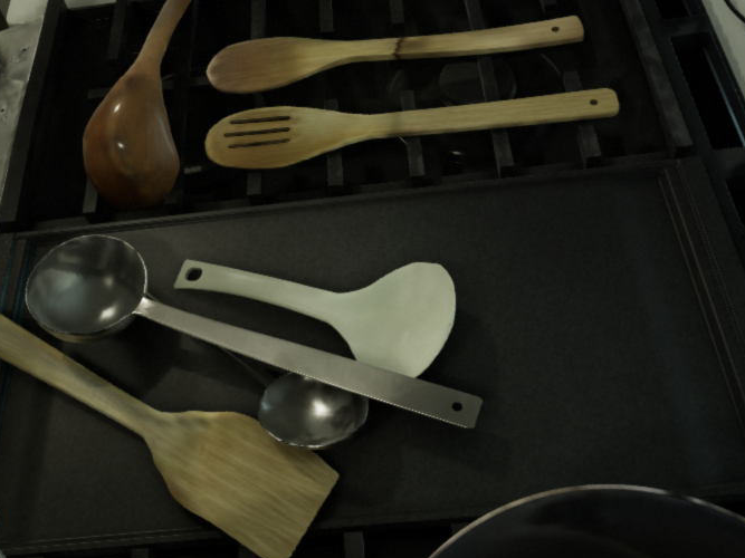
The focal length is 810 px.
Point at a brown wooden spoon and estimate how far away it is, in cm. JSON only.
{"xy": [132, 169], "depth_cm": 56.1}
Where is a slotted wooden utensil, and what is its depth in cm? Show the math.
Location: (327, 127)
Edges: (204, 143), (618, 108)
Apparent size = sqrt((618 - 204)**2 + (143 - 108)**2) = 415 px
Real size ~ 29.8 cm
Distance = focal length * real size / apparent size = 810 * 29.8 / 415 = 58.2 cm
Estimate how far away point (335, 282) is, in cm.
53.2
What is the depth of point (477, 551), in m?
0.314
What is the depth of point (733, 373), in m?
0.468
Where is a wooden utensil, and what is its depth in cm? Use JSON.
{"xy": [258, 470], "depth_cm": 45.9}
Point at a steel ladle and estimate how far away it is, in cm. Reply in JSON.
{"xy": [95, 269], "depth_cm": 54.2}
